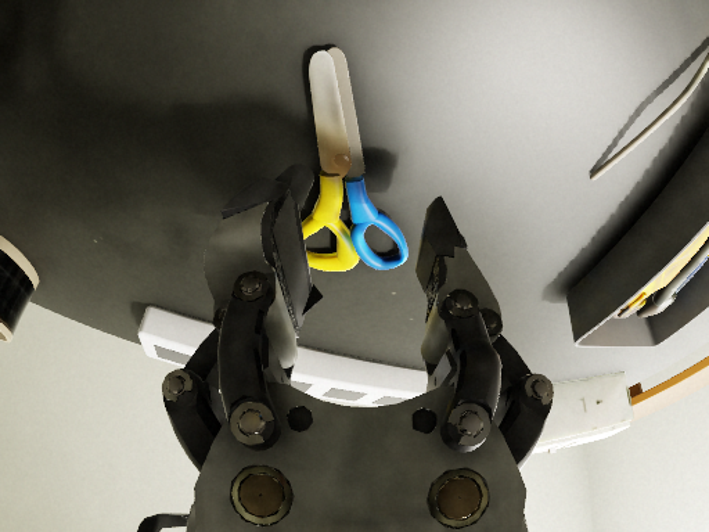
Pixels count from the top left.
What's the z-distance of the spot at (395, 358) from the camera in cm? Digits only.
29.8

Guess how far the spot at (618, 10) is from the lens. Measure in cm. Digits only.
6.9

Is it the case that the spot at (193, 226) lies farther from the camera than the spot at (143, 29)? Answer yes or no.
yes

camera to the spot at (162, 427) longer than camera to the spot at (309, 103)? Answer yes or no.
yes

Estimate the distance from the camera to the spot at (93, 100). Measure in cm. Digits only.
10.5

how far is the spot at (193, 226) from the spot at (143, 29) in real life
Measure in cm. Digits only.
10.9

